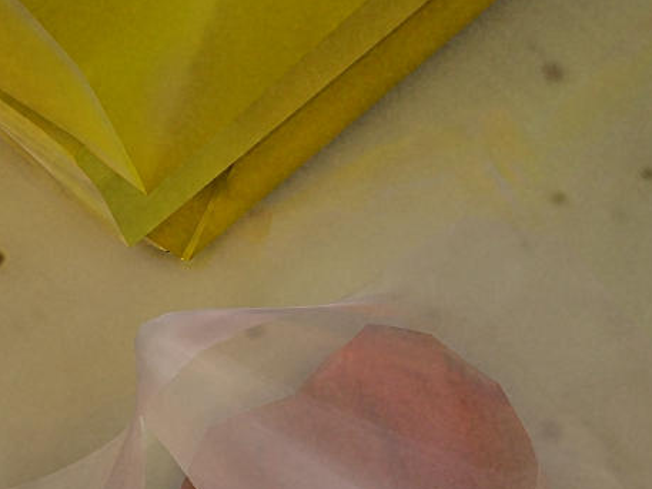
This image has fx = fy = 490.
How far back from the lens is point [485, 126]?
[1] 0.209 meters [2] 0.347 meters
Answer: [1] 0.209 meters
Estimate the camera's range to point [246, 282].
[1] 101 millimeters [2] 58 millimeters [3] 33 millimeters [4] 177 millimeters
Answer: [4] 177 millimeters
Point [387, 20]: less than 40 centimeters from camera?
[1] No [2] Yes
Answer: [2] Yes
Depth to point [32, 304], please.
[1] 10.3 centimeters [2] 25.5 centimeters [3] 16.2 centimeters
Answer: [3] 16.2 centimeters
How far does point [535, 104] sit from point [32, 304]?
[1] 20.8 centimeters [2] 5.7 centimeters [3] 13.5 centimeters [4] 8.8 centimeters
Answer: [1] 20.8 centimeters
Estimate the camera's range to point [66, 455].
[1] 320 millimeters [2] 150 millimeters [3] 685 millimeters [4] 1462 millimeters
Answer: [2] 150 millimeters
